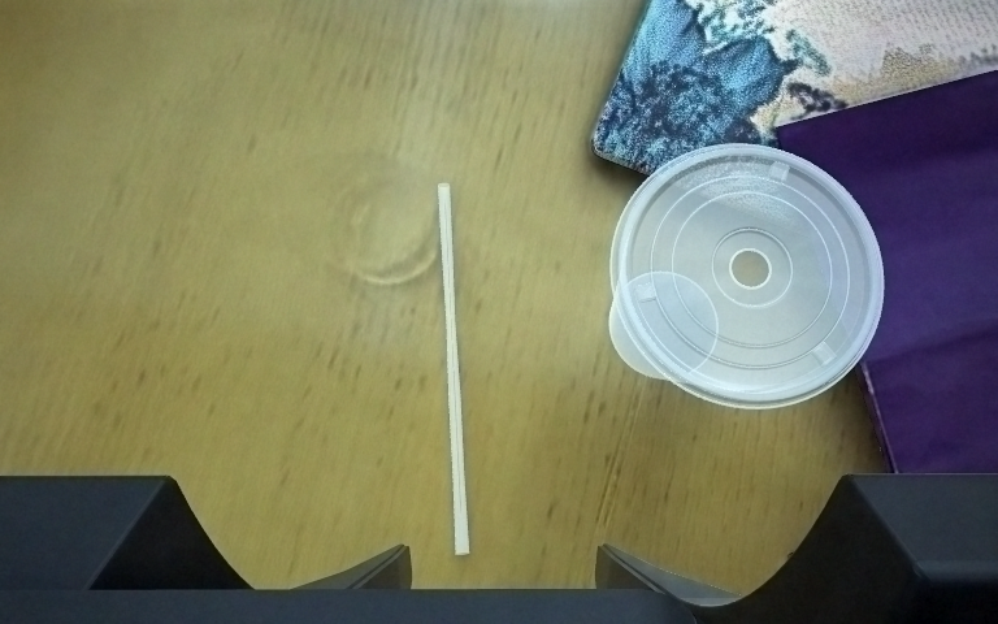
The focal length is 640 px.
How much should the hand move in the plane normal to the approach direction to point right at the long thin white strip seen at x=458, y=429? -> Left by 2.3 cm, down by 8.6 cm
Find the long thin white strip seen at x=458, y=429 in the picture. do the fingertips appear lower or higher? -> Lower
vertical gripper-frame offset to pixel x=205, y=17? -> Up by 9.5 cm
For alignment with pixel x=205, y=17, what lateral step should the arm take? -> Left by 17.7 cm
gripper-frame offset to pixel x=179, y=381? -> Left by 17.2 cm, down by 7.1 cm, forward by 17.2 cm
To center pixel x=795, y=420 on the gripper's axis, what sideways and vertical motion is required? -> Right by 15.6 cm, down by 8.7 cm
